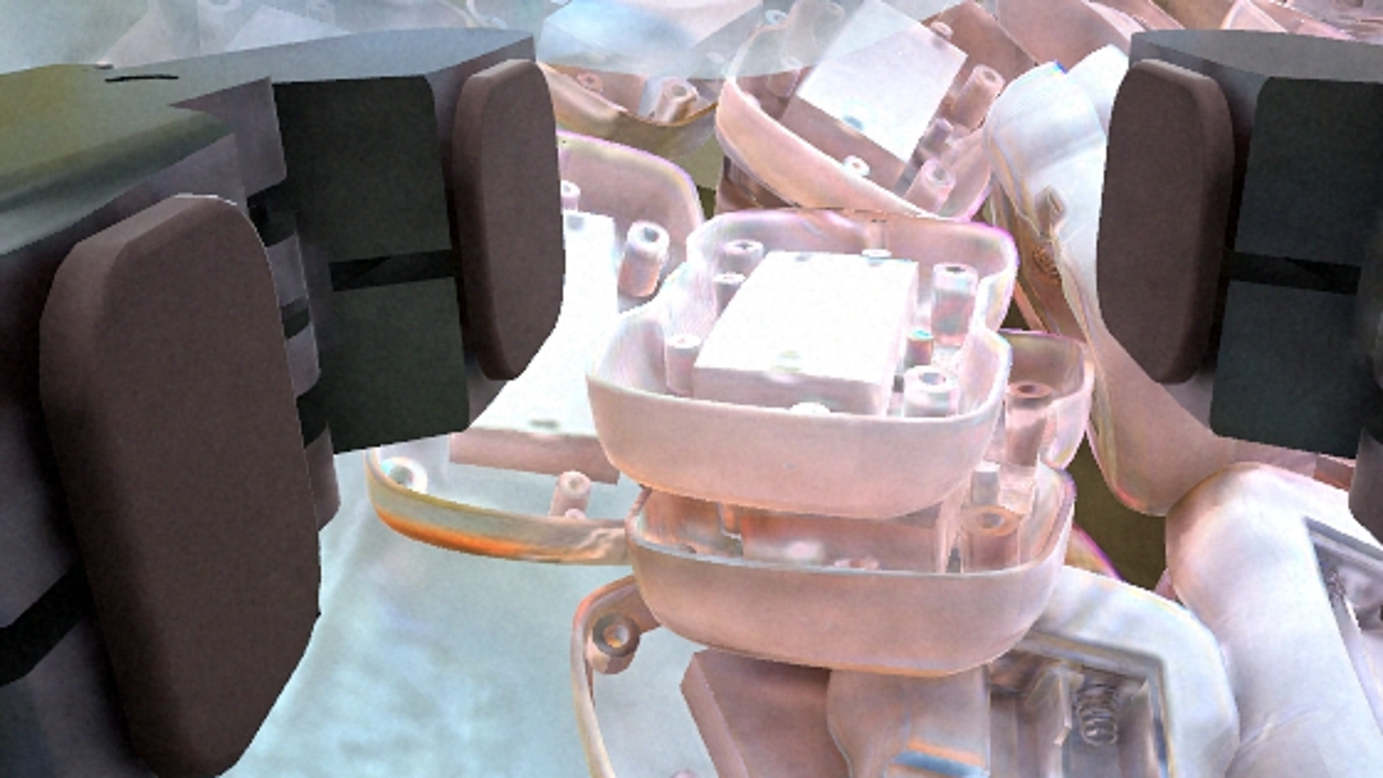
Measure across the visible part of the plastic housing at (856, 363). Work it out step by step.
Actual span ~ 5.7 cm
Edge pixels: (595, 342), (1009, 376)
Span in the image = sqrt((1009 - 595)**2 + (376 - 342)**2) = 415 px
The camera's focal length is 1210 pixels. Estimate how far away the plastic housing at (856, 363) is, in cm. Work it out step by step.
Distance from the camera = focal length * actual span / span in the image = 1210 * 5.7 / 415 = 16.6 cm
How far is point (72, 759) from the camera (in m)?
0.056
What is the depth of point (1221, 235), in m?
0.110
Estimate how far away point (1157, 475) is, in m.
0.201
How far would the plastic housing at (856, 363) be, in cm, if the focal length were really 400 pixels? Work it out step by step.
Distance from the camera = focal length * actual span / span in the image = 400 * 5.7 / 415 = 5.5 cm
